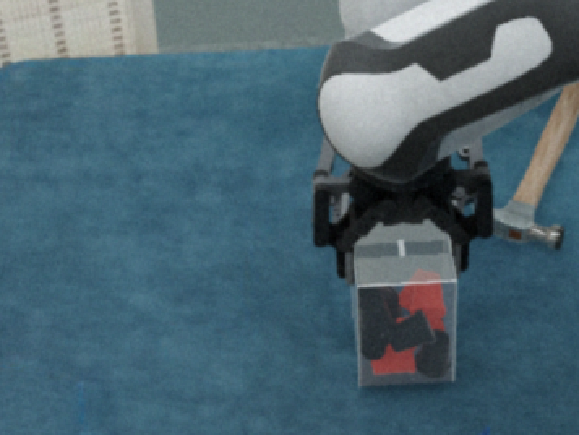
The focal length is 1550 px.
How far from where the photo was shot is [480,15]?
877mm

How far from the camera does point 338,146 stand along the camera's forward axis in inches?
39.46

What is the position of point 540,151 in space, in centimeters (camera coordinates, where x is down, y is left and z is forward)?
(-6.4, -24.3, 150.9)

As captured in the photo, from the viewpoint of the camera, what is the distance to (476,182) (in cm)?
120.1

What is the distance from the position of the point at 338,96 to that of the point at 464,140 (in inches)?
3.49

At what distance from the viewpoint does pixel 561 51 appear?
0.844 metres

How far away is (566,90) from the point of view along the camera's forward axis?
5.202ft

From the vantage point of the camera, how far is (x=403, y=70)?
93.7 cm

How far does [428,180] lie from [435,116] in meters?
0.235

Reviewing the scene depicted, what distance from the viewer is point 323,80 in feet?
3.257

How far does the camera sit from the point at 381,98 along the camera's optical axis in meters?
0.954

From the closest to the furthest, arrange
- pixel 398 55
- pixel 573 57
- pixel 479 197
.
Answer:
pixel 573 57 → pixel 398 55 → pixel 479 197

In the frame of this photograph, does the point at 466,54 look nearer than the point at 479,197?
Yes

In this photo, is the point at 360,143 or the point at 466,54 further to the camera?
the point at 360,143

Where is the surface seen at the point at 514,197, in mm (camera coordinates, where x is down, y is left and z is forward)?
(-19, -210, 1459)

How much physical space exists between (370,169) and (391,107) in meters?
0.057

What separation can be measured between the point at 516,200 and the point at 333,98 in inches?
20.06
